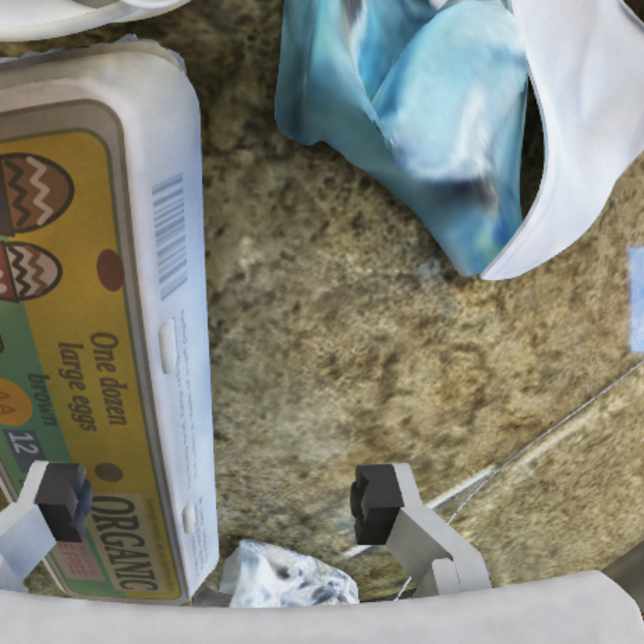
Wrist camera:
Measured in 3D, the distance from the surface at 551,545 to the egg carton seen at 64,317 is 0.440m.
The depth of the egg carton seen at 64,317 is 0.131m.
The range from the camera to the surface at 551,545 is 0.382m.
